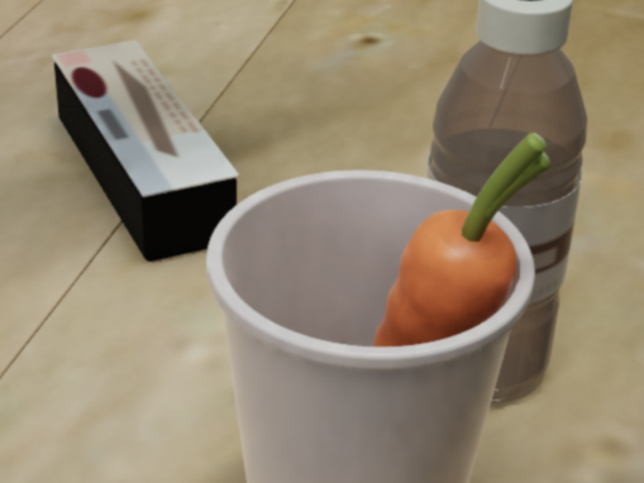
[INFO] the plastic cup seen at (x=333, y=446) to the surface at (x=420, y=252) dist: 2.6 inches
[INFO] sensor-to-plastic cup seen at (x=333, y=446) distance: 17.1 inches
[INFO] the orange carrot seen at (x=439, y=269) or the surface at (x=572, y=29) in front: the orange carrot seen at (x=439, y=269)
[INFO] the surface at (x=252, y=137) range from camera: 30.0 inches
